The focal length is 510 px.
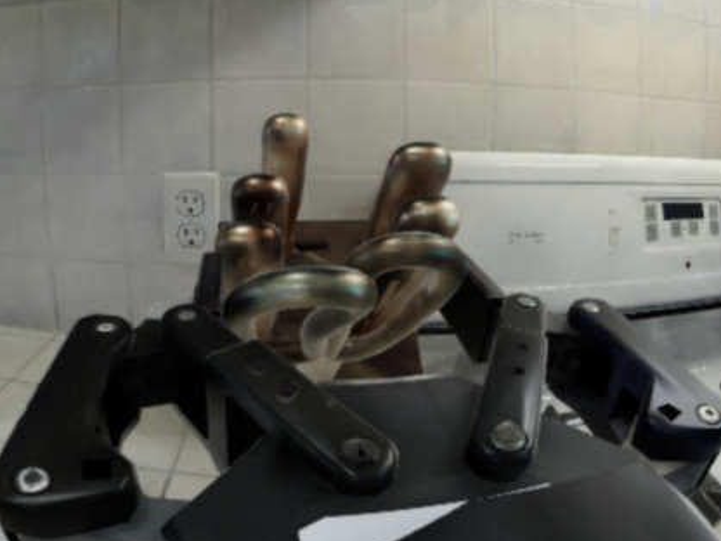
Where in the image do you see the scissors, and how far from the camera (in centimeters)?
[266,290], 12.3 centimeters

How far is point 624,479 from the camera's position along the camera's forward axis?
0.153 ft

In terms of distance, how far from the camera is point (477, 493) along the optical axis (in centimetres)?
7.5

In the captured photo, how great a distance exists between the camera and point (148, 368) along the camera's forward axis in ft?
0.353

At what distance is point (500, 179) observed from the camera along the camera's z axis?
492mm

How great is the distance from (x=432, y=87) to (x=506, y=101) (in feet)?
0.312

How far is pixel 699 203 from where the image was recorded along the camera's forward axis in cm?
53.0

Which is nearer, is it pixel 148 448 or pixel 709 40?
pixel 148 448

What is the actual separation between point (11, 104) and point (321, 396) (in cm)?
62.8

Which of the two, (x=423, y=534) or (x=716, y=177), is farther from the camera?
(x=716, y=177)

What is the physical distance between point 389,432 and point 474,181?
43.0cm

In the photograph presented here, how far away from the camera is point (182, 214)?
56.3 centimetres

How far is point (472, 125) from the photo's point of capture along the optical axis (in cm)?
57.5

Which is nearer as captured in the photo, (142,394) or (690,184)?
(142,394)

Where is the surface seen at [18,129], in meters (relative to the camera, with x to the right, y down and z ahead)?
(-0.420, -0.167, 0.510)

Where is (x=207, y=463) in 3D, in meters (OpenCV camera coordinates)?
(-0.125, 0.173, 0.412)

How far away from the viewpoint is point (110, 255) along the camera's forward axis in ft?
1.888

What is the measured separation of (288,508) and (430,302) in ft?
0.339
